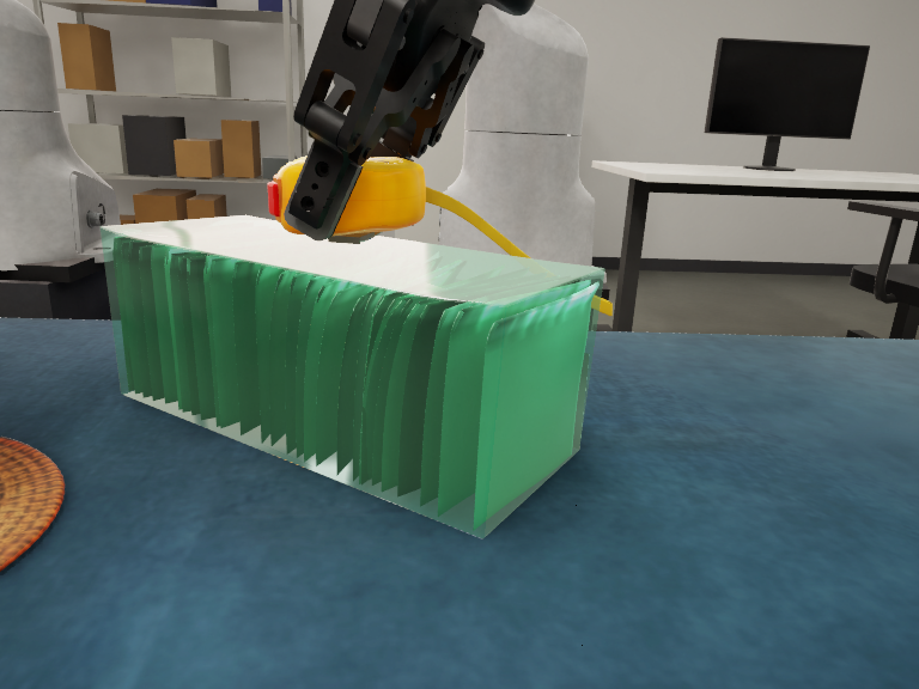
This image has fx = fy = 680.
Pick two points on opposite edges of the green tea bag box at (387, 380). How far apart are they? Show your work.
Real size ≈ 25.1 cm
Opposite edges: (113, 340), (585, 409)
Size in pixels = √((585 - 113)² + (409 - 340)²) = 477 px
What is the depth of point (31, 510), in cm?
26.5
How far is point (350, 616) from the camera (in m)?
0.222
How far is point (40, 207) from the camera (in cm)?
63.3
